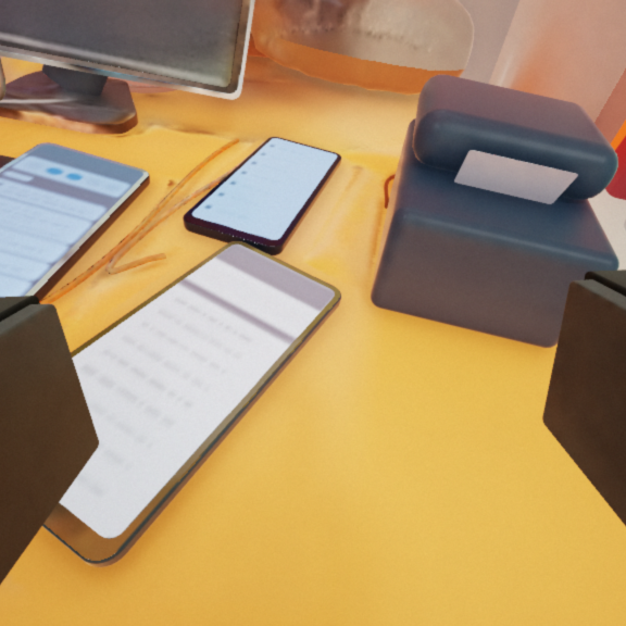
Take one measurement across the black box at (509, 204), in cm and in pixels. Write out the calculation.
True span ≈ 15.8 cm
Edge pixels: (481, 332), (534, 94)
Apparent span = √((534 − 481)² + (332 − 94)²) = 244 px
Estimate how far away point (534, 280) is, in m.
0.219
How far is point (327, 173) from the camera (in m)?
0.359
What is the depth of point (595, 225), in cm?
22.7
